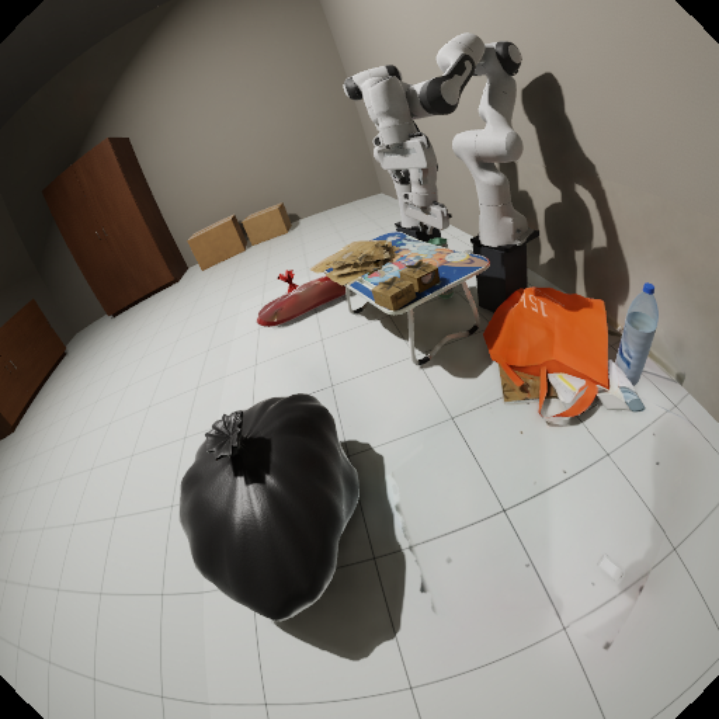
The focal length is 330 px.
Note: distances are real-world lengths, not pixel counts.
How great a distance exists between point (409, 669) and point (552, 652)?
0.890 ft

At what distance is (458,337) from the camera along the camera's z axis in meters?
1.12

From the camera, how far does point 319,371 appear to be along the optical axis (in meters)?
1.19

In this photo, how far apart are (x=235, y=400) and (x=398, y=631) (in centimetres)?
97.4

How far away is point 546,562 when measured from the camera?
1.647 feet

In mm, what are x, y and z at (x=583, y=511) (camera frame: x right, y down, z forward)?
(489, 332, 549)

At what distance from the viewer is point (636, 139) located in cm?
50.3

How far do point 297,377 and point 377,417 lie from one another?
39.6cm

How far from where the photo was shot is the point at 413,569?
0.59m

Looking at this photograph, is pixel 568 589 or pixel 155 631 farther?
pixel 155 631

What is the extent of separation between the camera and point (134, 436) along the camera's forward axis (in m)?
1.21

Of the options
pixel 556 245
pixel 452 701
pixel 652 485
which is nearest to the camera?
pixel 452 701

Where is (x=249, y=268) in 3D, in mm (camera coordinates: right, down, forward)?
(-888, -730, 2487)

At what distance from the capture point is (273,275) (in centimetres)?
215.9

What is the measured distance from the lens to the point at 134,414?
134.1 centimetres

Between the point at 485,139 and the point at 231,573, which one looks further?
the point at 485,139

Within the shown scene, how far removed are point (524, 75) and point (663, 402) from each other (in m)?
1.15
